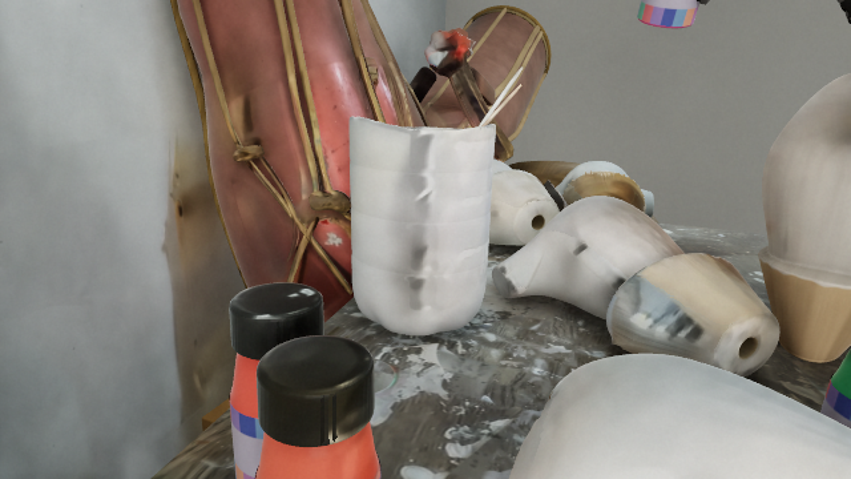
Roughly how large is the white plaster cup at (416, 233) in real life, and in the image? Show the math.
True span ≈ 13.5 cm
Endpoints: (412, 335), (422, 126)
Apparent span = √((422 - 412)² + (335 - 126)²) = 209 px
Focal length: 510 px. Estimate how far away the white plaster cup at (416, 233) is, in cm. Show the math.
Depth = focal length × true span / apparent span = 510 × 13.5 / 209 = 32.9 cm
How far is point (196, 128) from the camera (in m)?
0.70
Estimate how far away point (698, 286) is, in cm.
30.0
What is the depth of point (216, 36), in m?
0.58
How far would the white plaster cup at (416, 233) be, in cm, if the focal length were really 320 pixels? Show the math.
Depth = focal length × true span / apparent span = 320 × 13.5 / 209 = 20.7 cm
